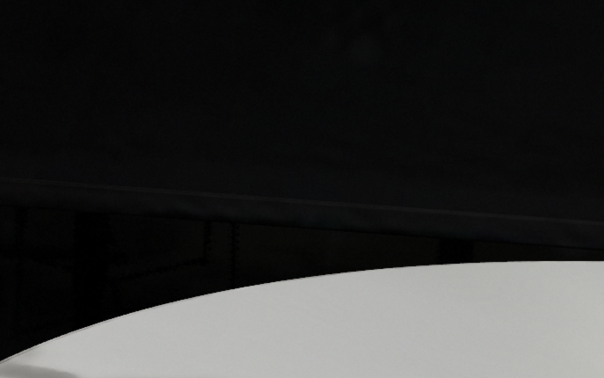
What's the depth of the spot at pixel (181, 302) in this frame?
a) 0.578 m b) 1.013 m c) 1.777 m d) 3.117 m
b)
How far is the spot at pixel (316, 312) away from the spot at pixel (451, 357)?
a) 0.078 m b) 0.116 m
a)
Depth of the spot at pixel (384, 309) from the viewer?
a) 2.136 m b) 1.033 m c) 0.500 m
b)
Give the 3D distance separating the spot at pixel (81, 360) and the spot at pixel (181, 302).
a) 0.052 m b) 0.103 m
b)
